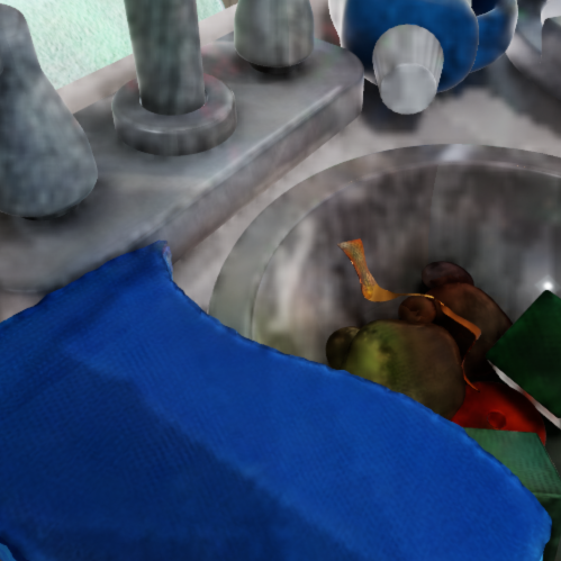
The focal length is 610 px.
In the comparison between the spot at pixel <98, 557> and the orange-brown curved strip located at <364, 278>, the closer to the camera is the spot at pixel <98, 557>.
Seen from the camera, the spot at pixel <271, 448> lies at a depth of 11.2 centimetres.
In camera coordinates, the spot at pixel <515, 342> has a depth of 19.0 centimetres.
